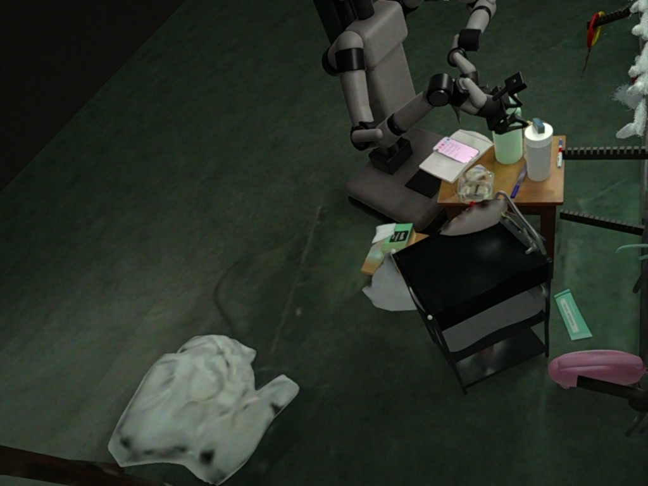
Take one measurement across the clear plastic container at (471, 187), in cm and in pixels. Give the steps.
Real size ≈ 11.1 cm
Endpoints: (457, 188), (493, 186)
Size in the image = √((493 − 457)² + (188 − 186)²) = 36 px
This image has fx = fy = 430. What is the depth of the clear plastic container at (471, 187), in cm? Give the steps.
Depth = focal length × real size ÷ size in the image = 430 × 11.1 ÷ 36 = 132.6 cm
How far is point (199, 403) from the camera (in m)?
1.724
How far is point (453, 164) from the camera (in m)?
1.479
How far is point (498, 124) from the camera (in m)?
1.136
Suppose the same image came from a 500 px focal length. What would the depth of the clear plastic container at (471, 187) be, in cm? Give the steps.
Depth = focal length × real size ÷ size in the image = 500 × 11.1 ÷ 36 = 154.2 cm
